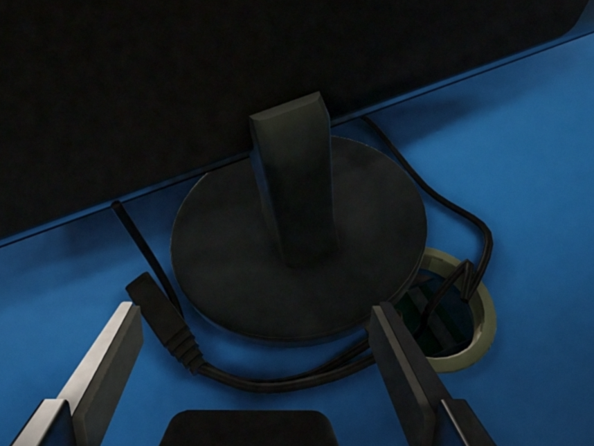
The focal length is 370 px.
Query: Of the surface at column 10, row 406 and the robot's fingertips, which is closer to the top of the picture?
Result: the robot's fingertips
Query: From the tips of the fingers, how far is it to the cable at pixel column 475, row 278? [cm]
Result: about 13.4 centimeters
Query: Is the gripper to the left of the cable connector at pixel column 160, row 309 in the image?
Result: no
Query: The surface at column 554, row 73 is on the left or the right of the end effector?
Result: right
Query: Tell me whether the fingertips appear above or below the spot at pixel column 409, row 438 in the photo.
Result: above
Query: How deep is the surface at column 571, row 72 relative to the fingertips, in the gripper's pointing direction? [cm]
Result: about 19.7 centimeters
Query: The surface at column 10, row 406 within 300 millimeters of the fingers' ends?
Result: yes
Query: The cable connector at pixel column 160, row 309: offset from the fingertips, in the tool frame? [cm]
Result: left 5.3 centimeters, down 3.2 centimeters, forward 5.3 centimeters
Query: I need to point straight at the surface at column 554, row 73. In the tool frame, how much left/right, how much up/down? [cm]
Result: right 24.9 centimeters, up 9.2 centimeters
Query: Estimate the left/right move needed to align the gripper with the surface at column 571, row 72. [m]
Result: right 0.261 meters
